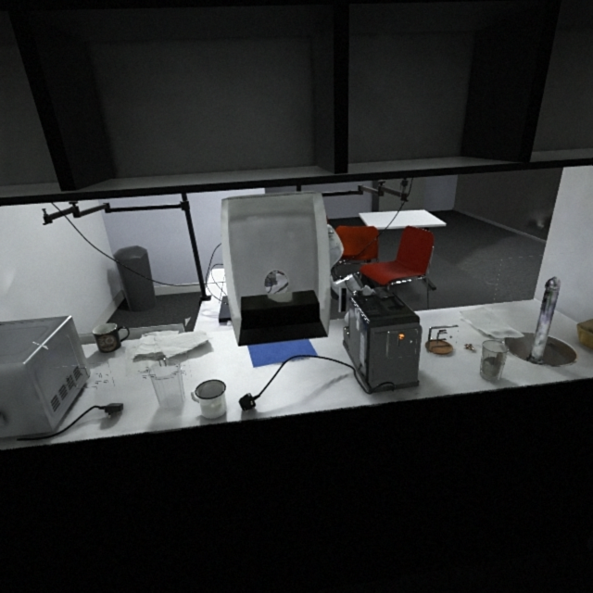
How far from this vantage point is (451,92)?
3.506ft

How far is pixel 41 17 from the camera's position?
0.716 meters

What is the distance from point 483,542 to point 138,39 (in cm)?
205.5

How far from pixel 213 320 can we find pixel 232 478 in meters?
1.002

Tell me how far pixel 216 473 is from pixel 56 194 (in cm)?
90.0

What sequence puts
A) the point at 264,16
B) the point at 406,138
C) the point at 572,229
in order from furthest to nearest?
the point at 572,229 → the point at 406,138 → the point at 264,16

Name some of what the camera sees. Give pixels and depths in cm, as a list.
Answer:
- white crumpled paper towels (189, 340): 152.7 cm
- white mug (214, 400): 109.8 cm
- red chair (420, 249): 342.2 cm
- paper towel (481, 321): 157.9 cm
- glass (489, 369): 120.1 cm

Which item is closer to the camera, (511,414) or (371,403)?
(371,403)

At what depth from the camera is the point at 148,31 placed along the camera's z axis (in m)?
0.846

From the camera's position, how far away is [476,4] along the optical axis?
775 mm

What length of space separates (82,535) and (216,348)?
73.1cm

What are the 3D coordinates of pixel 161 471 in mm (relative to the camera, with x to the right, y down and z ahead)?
(-412, 533, 1138)

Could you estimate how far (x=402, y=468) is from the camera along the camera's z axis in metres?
1.263

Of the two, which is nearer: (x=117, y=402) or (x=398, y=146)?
(x=398, y=146)

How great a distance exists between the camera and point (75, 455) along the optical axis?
107.5cm

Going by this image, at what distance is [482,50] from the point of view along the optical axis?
0.993 m

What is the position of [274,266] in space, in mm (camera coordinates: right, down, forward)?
(-63, -87, 1074)

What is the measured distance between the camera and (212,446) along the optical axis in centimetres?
112.4
